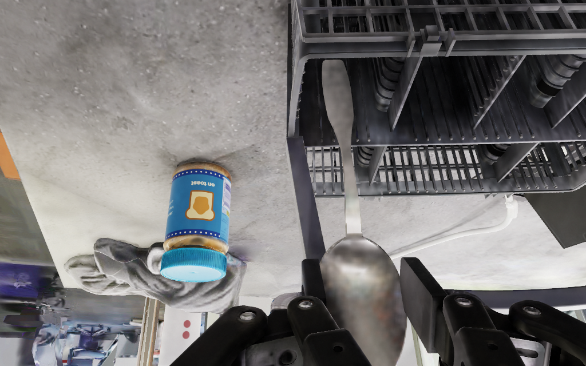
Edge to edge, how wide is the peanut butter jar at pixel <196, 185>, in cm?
7.0
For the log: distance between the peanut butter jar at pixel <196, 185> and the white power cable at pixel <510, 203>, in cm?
44.6
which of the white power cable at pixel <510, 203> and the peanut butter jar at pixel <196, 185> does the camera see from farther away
white power cable
